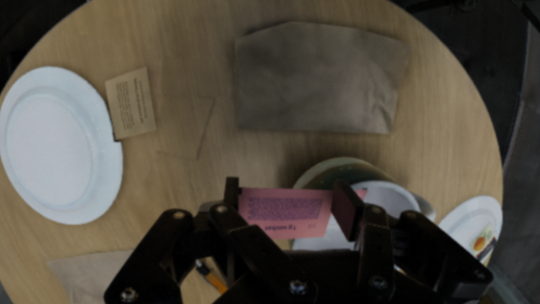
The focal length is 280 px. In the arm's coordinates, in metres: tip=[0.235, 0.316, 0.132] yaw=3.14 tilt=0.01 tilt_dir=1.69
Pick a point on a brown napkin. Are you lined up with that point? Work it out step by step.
Brown napkin: pixel (296, 75)
Going straight down, the gripper lands at: (269, 142)
Error right in the picture ≈ 0.021 m
Error up in the picture ≈ 0.066 m
Picture right, in the arm's axes = (cos(yaw), sin(yaw)) = (cos(3.14), sin(3.14)) = (-1.000, 0.002)
Picture up, in the arm's axes = (-sin(yaw), cos(yaw)) = (-0.002, -1.000)
Move = error right × picture right + error up × picture up = 0.021 × (-1.000, 0.002) + 0.066 × (-0.002, -1.000) = (-0.021, -0.066) m
Target = tip + move = (0.235, 0.316) + (-0.021, -0.066) = (0.214, 0.250) m
Distance to move = √((-0.021)² + (-0.066)²) = 0.069 m
Lined up (within 0.02 m)? 0.069 ≥ 0.02, so no
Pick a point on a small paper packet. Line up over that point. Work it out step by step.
Small paper packet: pixel (125, 121)
Going straight down, the gripper lands at: (269, 142)
Error right in the picture ≈ -0.141 m
Error up in the picture ≈ 0.020 m
Picture right, in the arm's axes = (cos(yaw), sin(yaw)) = (cos(3.14), sin(3.14)) = (-1.000, 0.002)
Picture up, in the arm's axes = (-sin(yaw), cos(yaw)) = (-0.002, -1.000)
Move = error right × picture right + error up × picture up = -0.141 × (-1.000, 0.002) + 0.020 × (-0.002, -1.000) = (0.141, -0.020) m
Target = tip + move = (0.235, 0.316) + (0.141, -0.020) = (0.376, 0.296) m
Distance to move = √(0.141² + (-0.020)²) = 0.142 m
Lined up before moving (within 0.02 m)? 0.142 ≥ 0.02, so no
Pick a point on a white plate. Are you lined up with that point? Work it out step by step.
White plate: pixel (70, 137)
Going straight down, the gripper lands at: (269, 142)
Error right in the picture ≈ -0.203 m
Error up in the picture ≈ 0.009 m
Picture right, in the arm's axes = (cos(yaw), sin(yaw)) = (cos(3.14), sin(3.14)) = (-1.000, 0.002)
Picture up, in the arm's axes = (-sin(yaw), cos(yaw)) = (-0.002, -1.000)
Move = error right × picture right + error up × picture up = -0.203 × (-1.000, 0.002) + 0.009 × (-0.002, -1.000) = (0.203, -0.009) m
Target = tip + move = (0.235, 0.316) + (0.203, -0.009) = (0.438, 0.307) m
Distance to move = √(0.203² + (-0.009)²) = 0.203 m
Lined up (within 0.02 m)? 0.203 ≥ 0.02, so no
